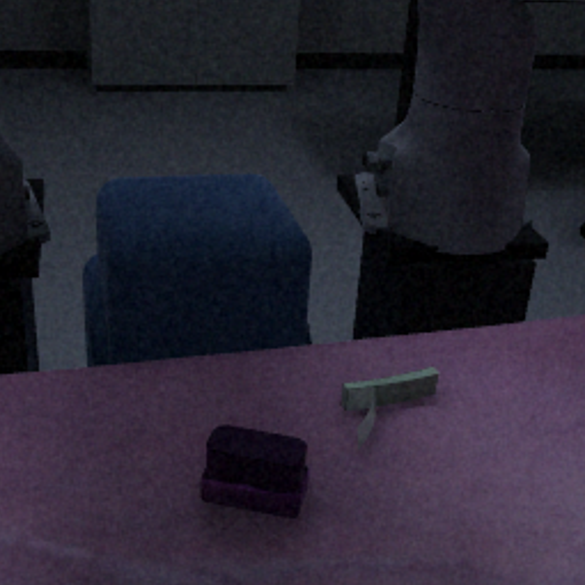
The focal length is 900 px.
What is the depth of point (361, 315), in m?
1.038
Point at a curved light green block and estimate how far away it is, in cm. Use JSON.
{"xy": [425, 384], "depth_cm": 67.5}
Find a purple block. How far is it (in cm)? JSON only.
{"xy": [237, 480], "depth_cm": 54.8}
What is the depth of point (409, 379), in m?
0.666
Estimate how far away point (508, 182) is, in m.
0.891
